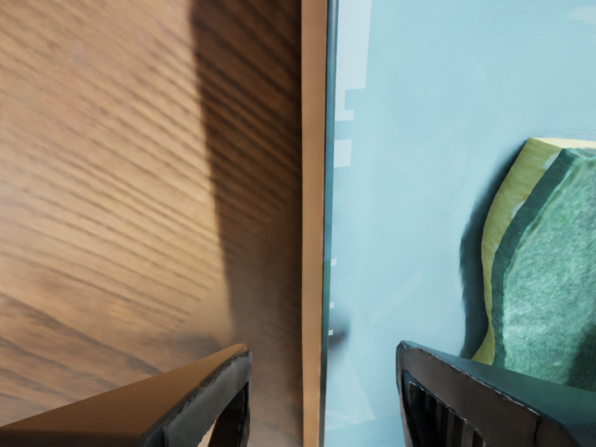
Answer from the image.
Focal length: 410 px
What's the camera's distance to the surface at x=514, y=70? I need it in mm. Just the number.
106
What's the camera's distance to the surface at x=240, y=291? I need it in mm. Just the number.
136
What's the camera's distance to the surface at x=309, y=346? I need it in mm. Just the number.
119
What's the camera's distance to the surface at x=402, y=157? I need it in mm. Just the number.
112
